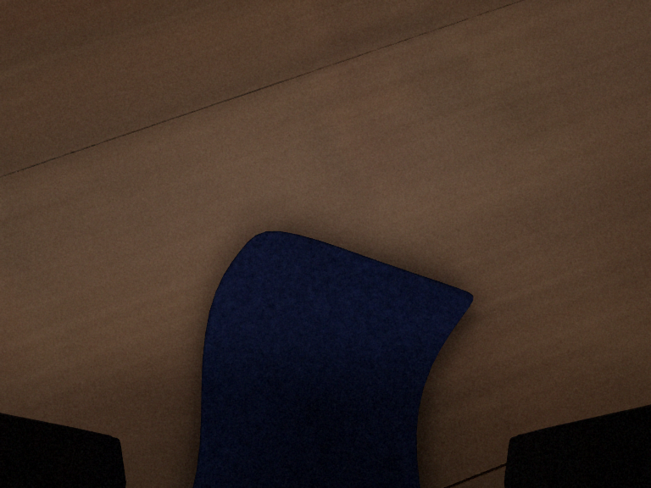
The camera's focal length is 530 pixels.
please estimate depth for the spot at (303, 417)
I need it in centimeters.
15.3 centimeters
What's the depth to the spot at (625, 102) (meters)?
0.190 meters
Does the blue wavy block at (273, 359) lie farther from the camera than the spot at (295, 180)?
no
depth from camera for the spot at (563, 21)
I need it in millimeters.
196 millimeters
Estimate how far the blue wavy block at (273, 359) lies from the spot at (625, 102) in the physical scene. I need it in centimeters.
15.3 centimeters
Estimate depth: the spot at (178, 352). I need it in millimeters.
176 millimeters
